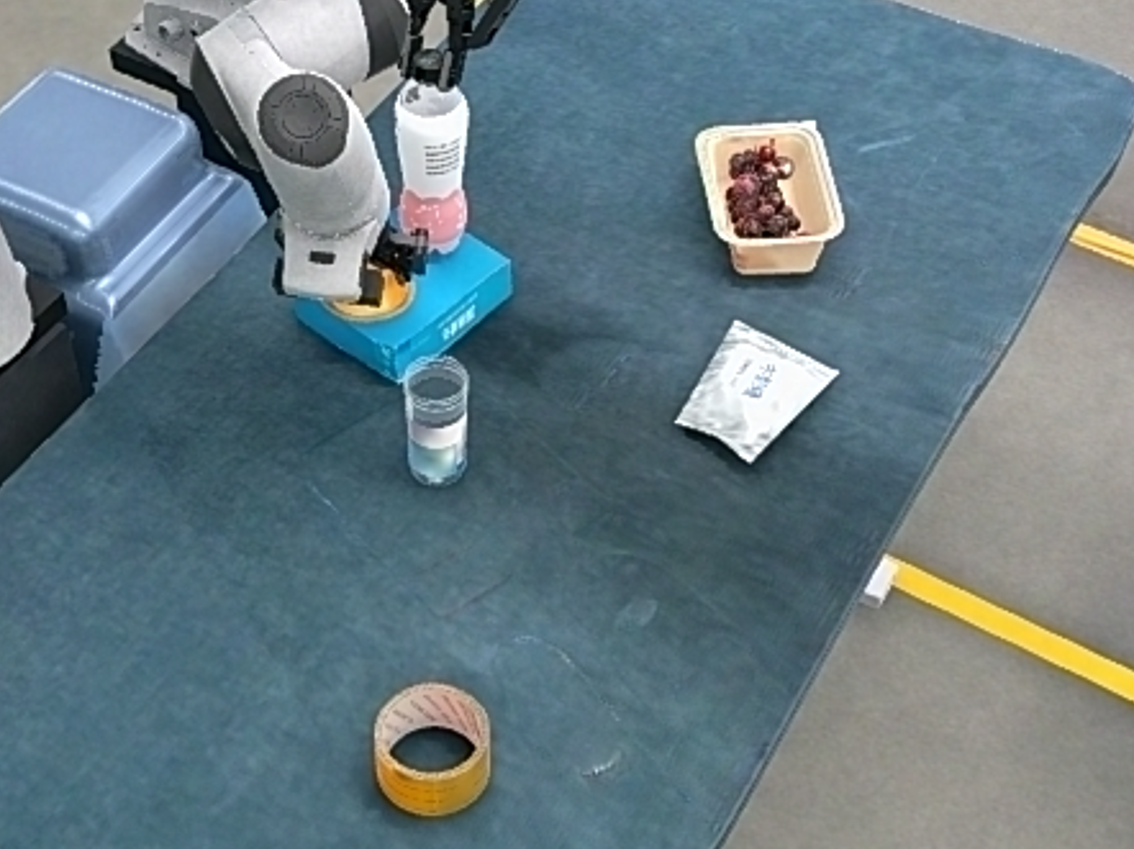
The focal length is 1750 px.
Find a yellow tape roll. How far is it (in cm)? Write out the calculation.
Location: (447, 791)
Edges: (432, 682), (432, 815)
Span in the image = 815 - 682 = 133 px
Physical span ≈ 10.5 cm
Distance = focal length · physical span / span in the image = 1750 · 10.5 / 133 = 138.2 cm
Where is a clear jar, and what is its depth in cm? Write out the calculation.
Location: (447, 457)
Edges: (434, 356), (434, 484)
Span in the image = 484 - 356 = 128 px
Physical span ≈ 11.7 cm
Distance = focal length · physical span / span in the image = 1750 · 11.7 / 128 = 160.0 cm
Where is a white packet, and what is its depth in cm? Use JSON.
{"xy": [742, 401], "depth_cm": 161.0}
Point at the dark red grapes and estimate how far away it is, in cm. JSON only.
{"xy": [758, 175], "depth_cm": 177.9}
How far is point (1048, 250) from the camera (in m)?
1.801
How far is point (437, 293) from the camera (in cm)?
166.4
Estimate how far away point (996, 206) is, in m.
1.840
